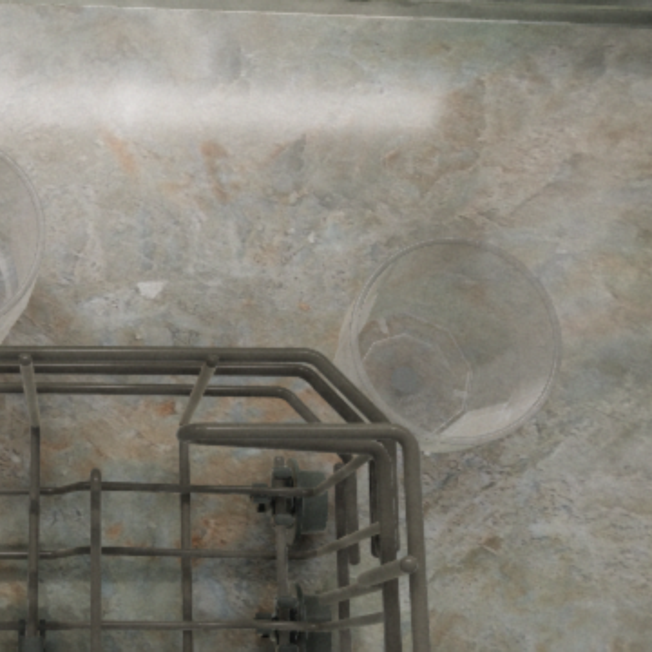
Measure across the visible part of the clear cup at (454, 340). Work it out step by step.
Actual size ≈ 8.3 cm
Edges: (378, 264), (532, 418)
Apparent size = √((532 - 378)² + (418 - 264)²) = 218 px
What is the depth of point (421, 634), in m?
0.367
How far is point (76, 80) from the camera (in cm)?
65.5
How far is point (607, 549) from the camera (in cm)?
61.7
